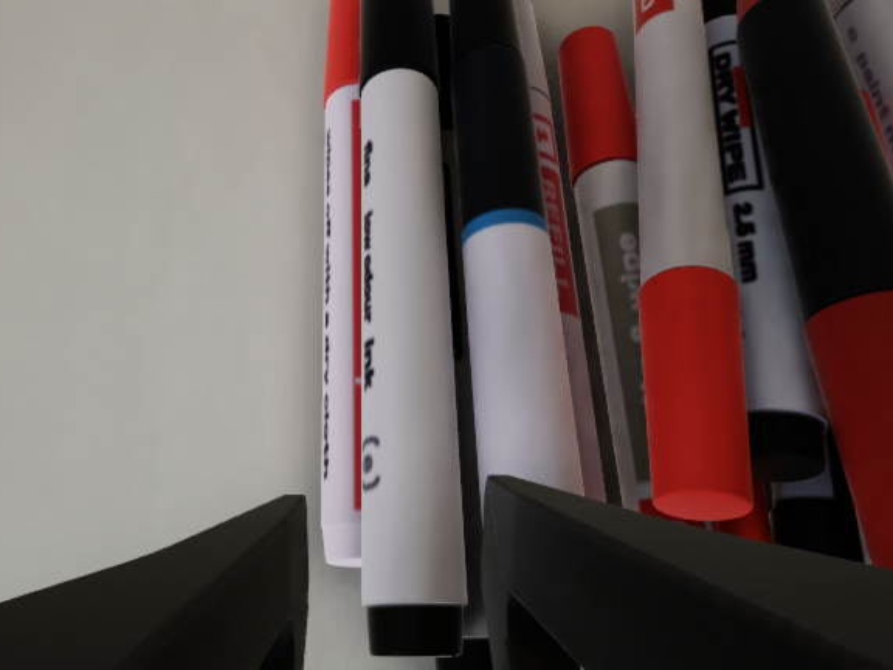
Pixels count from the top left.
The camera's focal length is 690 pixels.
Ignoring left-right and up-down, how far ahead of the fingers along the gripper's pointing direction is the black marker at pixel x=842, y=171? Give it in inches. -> 1.7 inches
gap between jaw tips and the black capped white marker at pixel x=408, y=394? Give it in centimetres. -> 3.0 centimetres
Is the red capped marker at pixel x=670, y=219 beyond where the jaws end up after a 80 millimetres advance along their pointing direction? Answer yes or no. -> no
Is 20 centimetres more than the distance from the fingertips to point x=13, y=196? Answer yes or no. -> yes
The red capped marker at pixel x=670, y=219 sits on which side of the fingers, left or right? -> right
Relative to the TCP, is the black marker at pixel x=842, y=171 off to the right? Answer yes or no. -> yes
